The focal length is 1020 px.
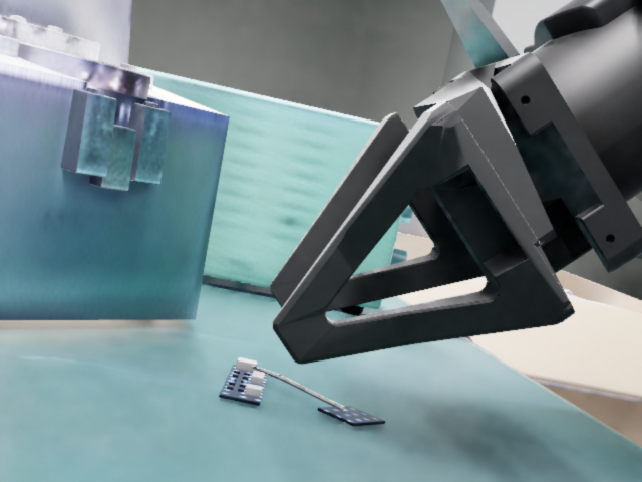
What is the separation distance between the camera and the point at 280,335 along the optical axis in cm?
29.0

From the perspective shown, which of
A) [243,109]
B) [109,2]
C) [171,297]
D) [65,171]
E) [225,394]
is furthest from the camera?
[243,109]

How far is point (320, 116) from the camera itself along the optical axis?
53.7 centimetres

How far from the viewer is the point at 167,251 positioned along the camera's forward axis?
0.40m

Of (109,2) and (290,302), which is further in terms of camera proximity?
(109,2)

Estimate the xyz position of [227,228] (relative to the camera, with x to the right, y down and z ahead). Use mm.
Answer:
(-50, -7, 539)

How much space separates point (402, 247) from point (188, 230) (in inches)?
51.51

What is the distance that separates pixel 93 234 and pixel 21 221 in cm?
3.4

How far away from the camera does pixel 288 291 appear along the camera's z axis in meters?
0.36

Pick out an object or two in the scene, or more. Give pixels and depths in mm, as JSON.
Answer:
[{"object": "small circuit board", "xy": [246, 383], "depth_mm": 334}]

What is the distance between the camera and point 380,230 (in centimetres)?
28.0

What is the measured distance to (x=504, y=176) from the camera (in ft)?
0.89

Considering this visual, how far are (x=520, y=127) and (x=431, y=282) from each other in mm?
102

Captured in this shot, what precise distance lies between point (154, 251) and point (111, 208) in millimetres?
31

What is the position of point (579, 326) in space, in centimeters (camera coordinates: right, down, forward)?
(28.3, 9.4, 111.3)

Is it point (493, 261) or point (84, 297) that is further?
point (84, 297)

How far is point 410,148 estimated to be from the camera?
0.27 meters

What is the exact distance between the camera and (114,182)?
363 millimetres
